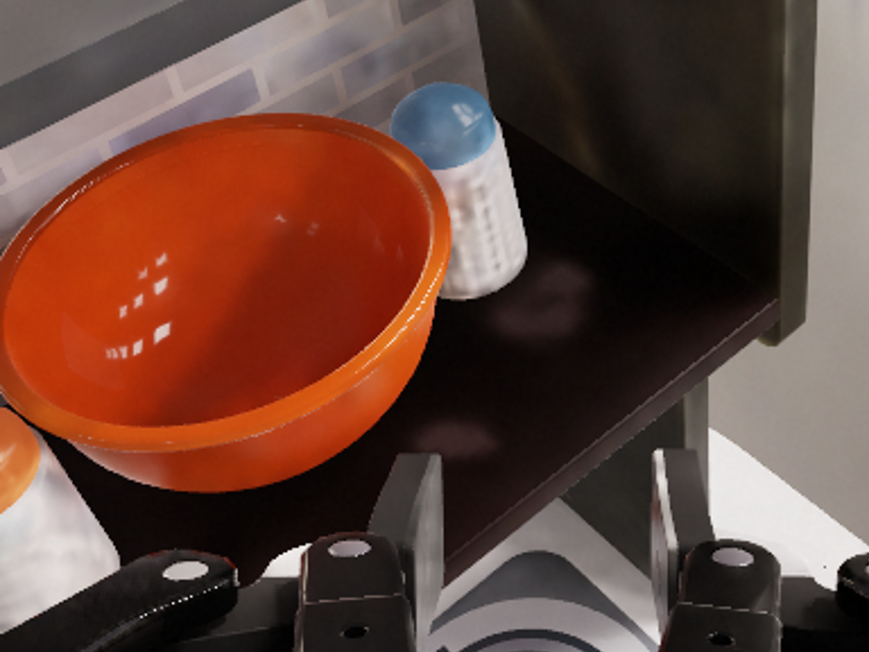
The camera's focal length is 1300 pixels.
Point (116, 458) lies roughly 5 inches from the fingertips.
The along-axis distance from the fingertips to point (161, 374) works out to 5 inches.
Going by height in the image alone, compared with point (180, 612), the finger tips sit higher.
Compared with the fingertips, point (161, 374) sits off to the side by 4 inches left.
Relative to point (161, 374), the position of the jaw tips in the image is lower.
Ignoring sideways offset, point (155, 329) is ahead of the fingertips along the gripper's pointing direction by 5 inches.
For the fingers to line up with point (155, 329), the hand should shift 4 inches left.
